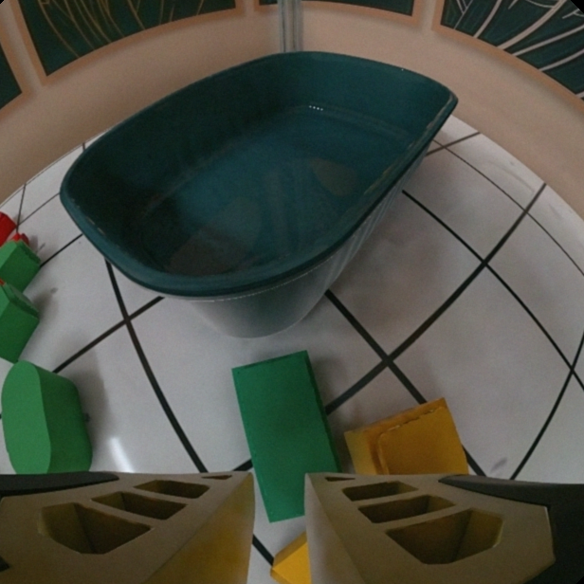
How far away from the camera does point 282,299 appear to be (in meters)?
0.091

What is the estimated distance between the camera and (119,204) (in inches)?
6.02

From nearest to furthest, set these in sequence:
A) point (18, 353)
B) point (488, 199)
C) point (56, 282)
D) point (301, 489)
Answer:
point (301, 489)
point (18, 353)
point (56, 282)
point (488, 199)

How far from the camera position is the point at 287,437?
0.091 m

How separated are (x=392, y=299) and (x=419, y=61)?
33.9cm

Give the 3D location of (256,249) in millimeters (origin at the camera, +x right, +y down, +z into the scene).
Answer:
(-19, -23, 152)

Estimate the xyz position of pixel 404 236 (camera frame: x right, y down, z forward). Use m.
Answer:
(0.071, -0.035, 0.165)

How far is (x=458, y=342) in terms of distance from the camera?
0.131 m

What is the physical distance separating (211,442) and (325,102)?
11.15 inches

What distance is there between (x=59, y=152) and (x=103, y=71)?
0.144 meters

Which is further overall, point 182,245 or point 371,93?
point 371,93

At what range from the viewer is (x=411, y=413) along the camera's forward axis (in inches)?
3.17

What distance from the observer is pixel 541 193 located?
199 millimetres

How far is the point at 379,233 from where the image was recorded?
0.166 m

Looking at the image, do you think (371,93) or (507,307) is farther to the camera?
(371,93)

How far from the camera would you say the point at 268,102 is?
8.45 inches

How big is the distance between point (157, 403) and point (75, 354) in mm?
67

